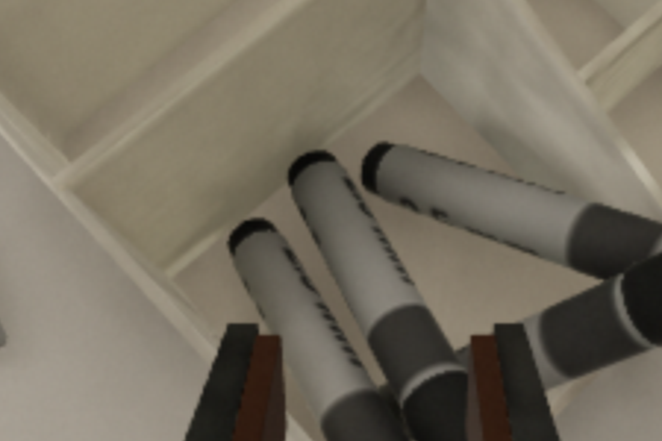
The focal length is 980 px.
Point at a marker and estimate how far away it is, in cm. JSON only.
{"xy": [301, 313], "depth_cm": 25.0}
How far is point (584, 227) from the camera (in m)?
0.235
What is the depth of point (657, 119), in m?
0.303
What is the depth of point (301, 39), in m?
0.223
